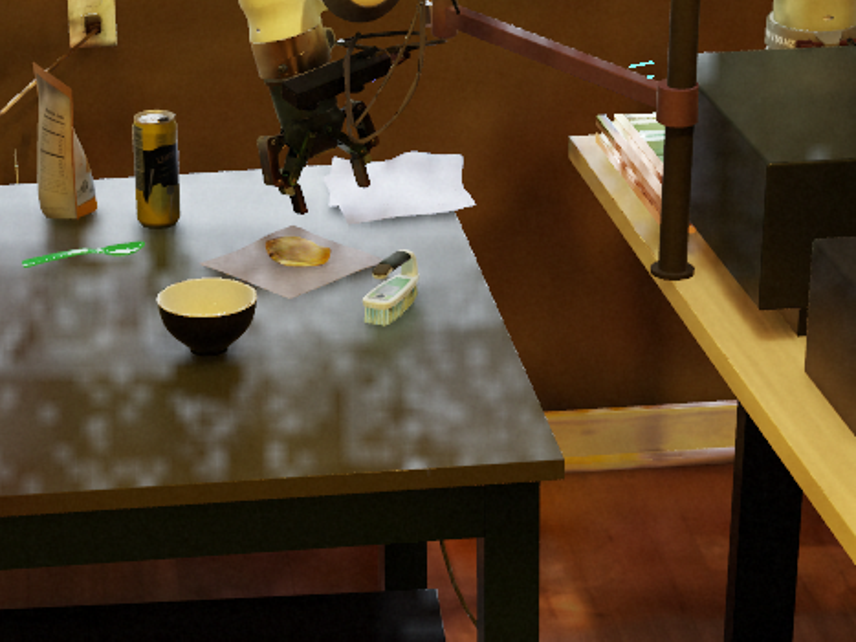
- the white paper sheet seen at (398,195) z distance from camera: 3.8 m
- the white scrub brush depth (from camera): 3.4 m
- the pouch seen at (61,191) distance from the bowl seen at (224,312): 0.4 m
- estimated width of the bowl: 0.1 m
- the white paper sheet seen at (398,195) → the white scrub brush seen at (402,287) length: 0.4 m
